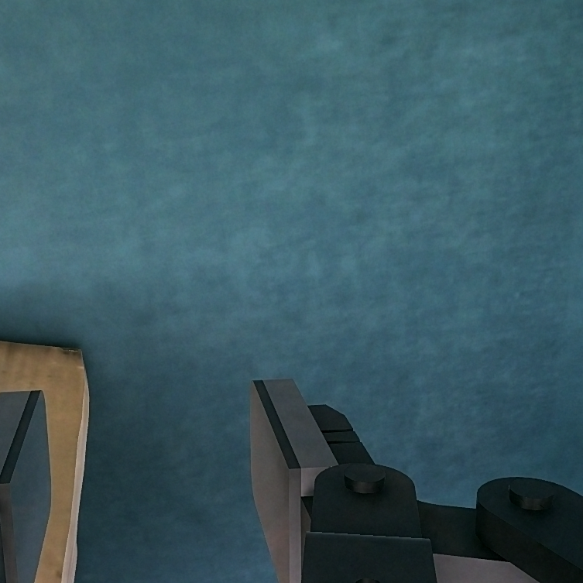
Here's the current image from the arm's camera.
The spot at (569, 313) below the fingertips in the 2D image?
No
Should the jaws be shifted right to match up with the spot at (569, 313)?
Yes
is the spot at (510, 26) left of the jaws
No
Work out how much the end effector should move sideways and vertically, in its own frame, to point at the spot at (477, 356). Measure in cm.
17.0cm to the right, then 8.6cm down
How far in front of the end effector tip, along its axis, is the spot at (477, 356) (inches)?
Approx. 11.7in
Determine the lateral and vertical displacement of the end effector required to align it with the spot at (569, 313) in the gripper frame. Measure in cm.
21.1cm to the right, then 6.2cm down
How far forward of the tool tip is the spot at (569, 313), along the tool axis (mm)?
Approx. 288mm
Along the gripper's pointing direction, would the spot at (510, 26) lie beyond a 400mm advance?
No
